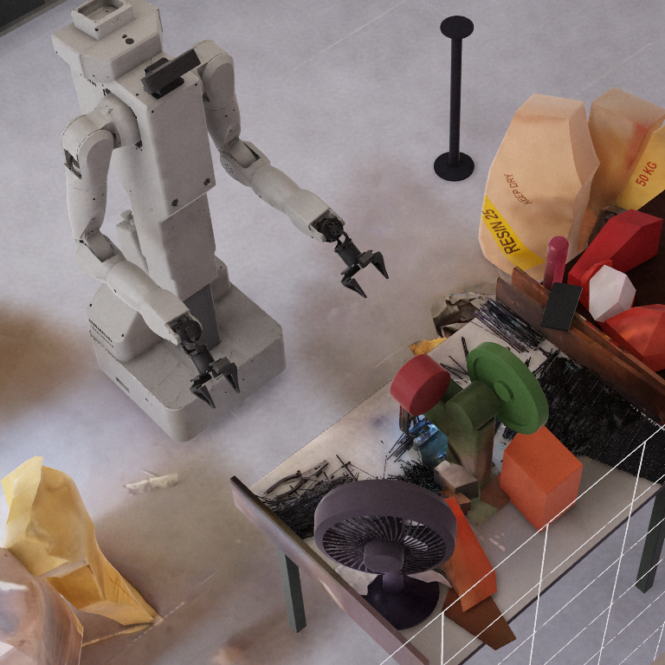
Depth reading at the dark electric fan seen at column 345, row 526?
Estimated at 349 centimeters.

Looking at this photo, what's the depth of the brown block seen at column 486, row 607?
It's 375 centimeters away.

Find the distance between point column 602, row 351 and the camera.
409 centimeters, roughly.

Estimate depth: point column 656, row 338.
Somewhere near 411 centimeters.

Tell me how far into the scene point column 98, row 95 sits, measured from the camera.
Approximately 412 centimeters.

